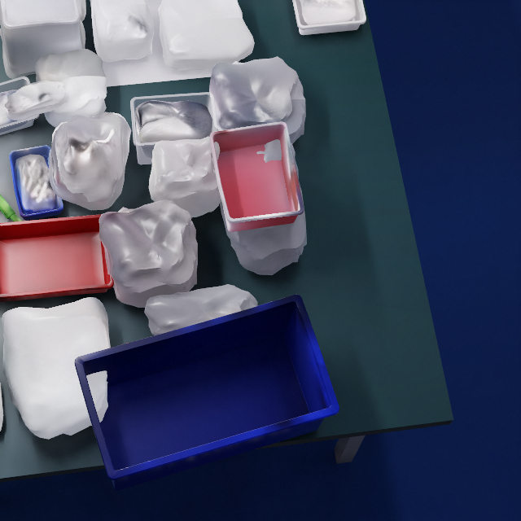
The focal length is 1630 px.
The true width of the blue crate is 0.9 feet.
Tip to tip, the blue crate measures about 1.6 feet.
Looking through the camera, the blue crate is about 11.3 feet away.
